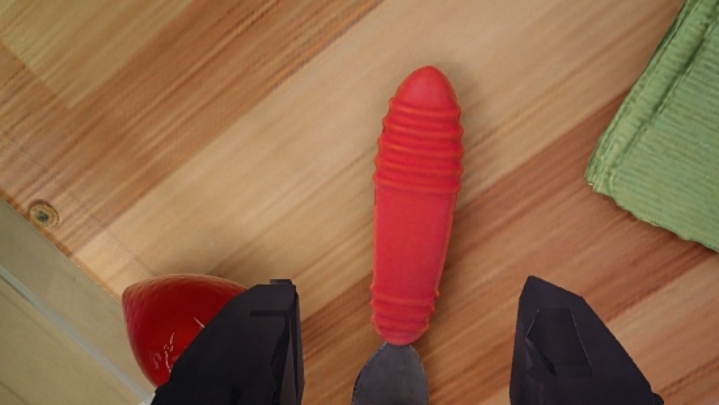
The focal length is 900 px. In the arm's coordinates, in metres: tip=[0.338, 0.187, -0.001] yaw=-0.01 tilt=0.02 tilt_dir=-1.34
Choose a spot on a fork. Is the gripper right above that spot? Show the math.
Fork: pixel (423, 164)
Spot straight below the gripper: (408, 175)
Error right in the image ≈ 0.005 m
Error up in the image ≈ 0.003 m
Image right, in the arm's axes = (cos(yaw), sin(yaw)) = (cos(-0.01), sin(-0.01)) = (1.000, -0.010)
Image up, in the arm's axes = (-sin(yaw), cos(yaw)) = (0.010, 1.000)
Move = error right × image right + error up × image up = 0.005 × (1.000, -0.010) + 0.003 × (0.010, 1.000) = (0.005, 0.003) m
Target = tip + move = (0.338, 0.187) + (0.005, 0.003) = (0.343, 0.190) m
Length of the move = √(0.005² + 0.003²) = 0.006 m
Lined up (within 0.02 m)? 0.006 < 0.02, so yes
